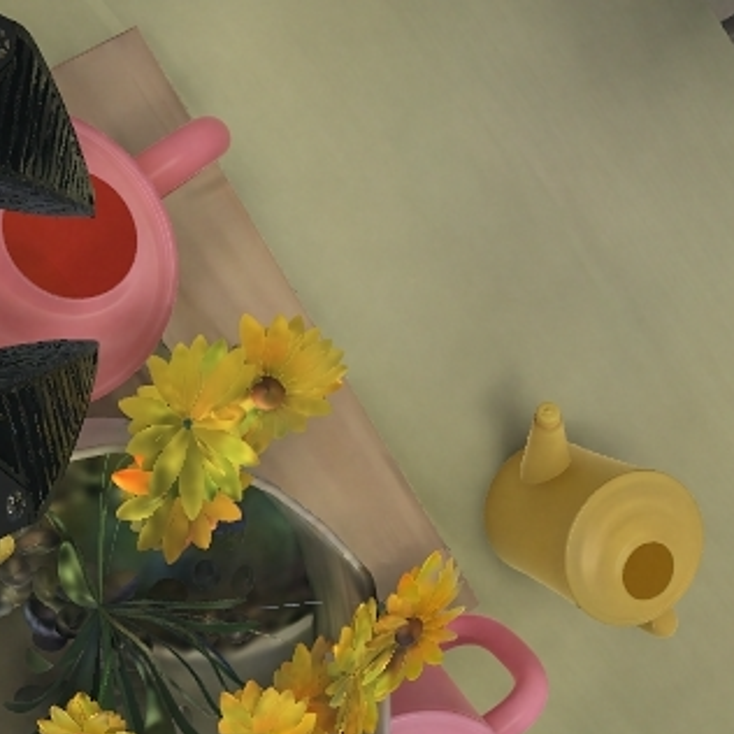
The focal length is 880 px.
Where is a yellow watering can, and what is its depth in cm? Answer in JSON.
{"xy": [593, 558], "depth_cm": 51.3}
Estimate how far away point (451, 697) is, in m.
0.35
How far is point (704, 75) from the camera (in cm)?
63.7
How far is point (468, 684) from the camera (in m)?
0.63
